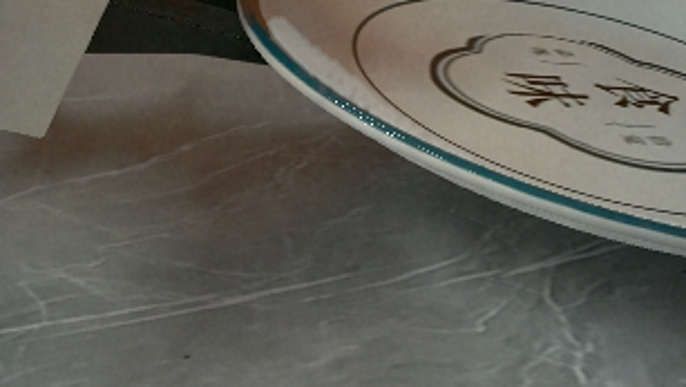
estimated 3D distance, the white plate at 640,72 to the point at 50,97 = 17.7 cm
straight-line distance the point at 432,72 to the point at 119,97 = 8.9 cm
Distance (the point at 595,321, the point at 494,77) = 8.0 cm
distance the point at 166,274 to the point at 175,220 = 2.4 cm
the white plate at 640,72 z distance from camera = 34.9 cm
